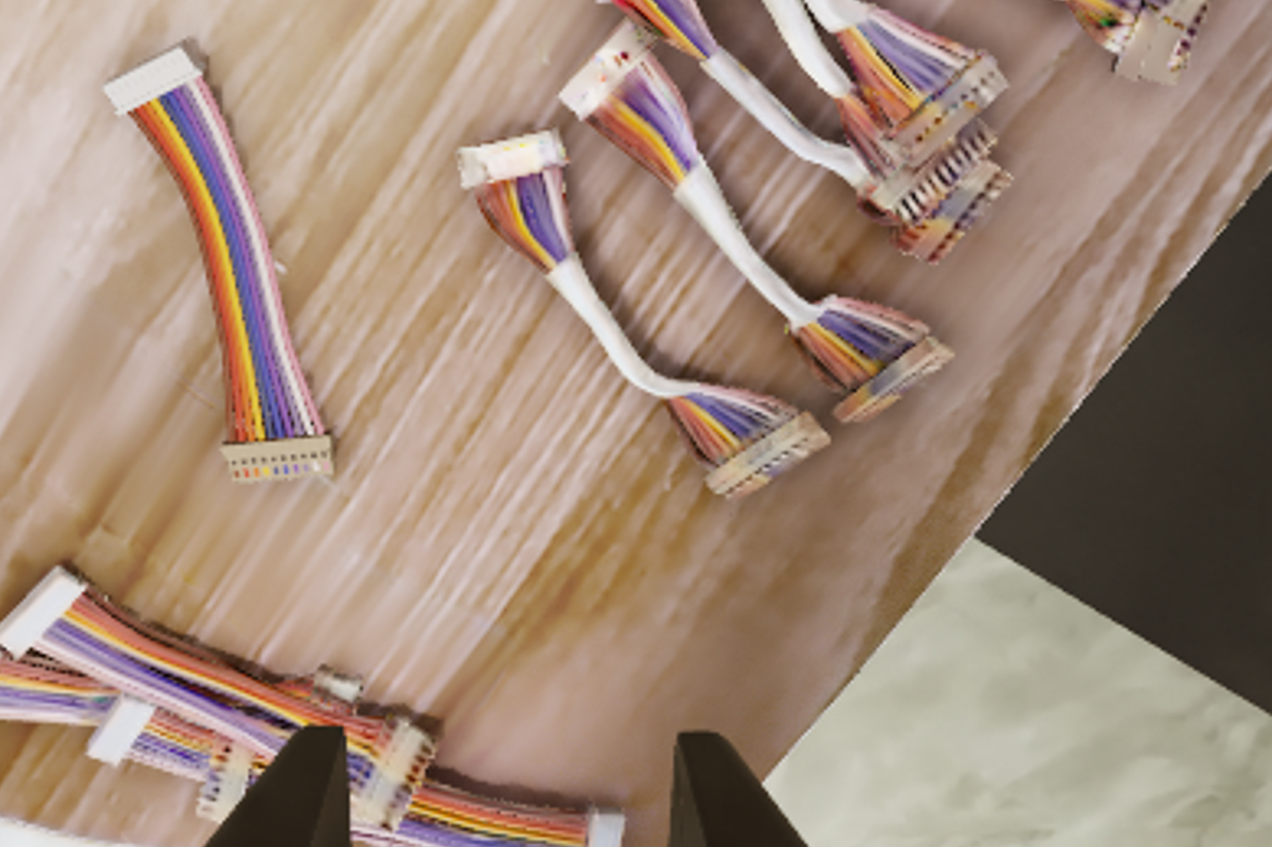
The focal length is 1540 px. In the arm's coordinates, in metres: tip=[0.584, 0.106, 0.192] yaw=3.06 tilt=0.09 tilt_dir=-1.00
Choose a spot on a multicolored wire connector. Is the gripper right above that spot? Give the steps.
Multicolored wire connector: pixel (70, 616)
Where the gripper would land: (584, 10)
Error right in the image ~ -0.125 m
Error up in the image ~ -0.157 m
Image right, in the arm's axes = (cos(yaw), sin(yaw)) = (cos(3.06), sin(3.06)) = (-0.997, 0.082)
Image up, in the arm's axes = (-sin(yaw), cos(yaw)) = (-0.082, -0.997)
Move = error right * image right + error up * image up = -0.125 * (-0.997, 0.082) + (-0.157) * (-0.082, -0.997) = (0.137, 0.146) m
Goal = tip + move = (0.584, 0.106) + (0.137, 0.146) = (0.721, 0.252) m
Distance to move = sqrt(0.137**2 + 0.146**2) = 0.200 m
Lined up (within 0.02 m)? 0.200 >= 0.02, so no
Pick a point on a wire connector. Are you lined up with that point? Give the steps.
Wire connector: pixel (541, 155)
Where the gripper would land: (584, 10)
Error right in the image ~ -0.009 m
Error up in the image ~ -0.030 m
Image right, in the arm's axes = (cos(yaw), sin(yaw)) = (cos(3.06), sin(3.06)) = (-0.997, 0.082)
Image up, in the arm's axes = (-sin(yaw), cos(yaw)) = (-0.082, -0.997)
Move = error right * image right + error up * image up = -0.009 * (-0.997, 0.082) + (-0.030) * (-0.082, -0.997) = (0.011, 0.029) m
Goal = tip + move = (0.584, 0.106) + (0.011, 0.029) = (0.595, 0.135) m
Distance to move = sqrt(0.011**2 + 0.029**2) = 0.031 m
Lined up (within 0.02 m)? 0.031 >= 0.02, so no
